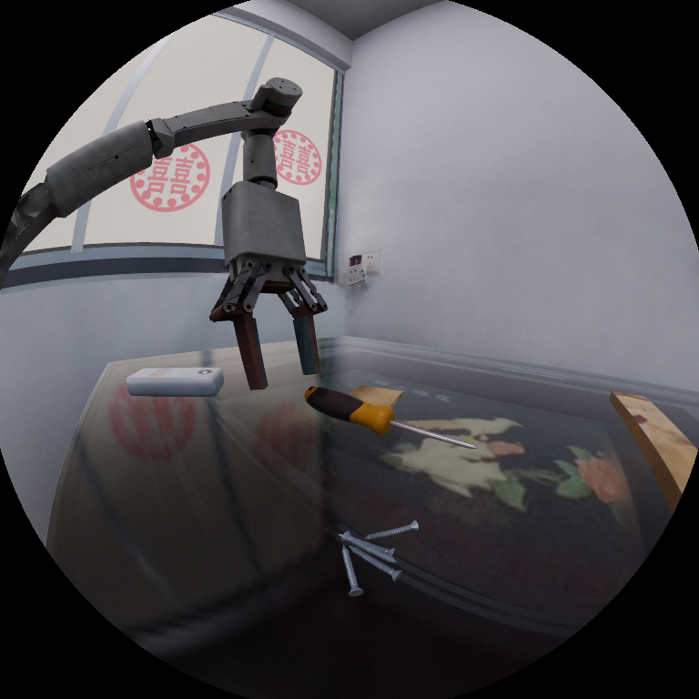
- Euclidean distance the long light wooden plank at 622,401 to the white power bank at 157,380: 667mm
- the long light wooden plank at 622,401 depth estimate: 202mm
- the spot at 109,292 behind the white power bank at 157,380 (depth): 146mm
- depth reading for the spot at 132,266: 486mm
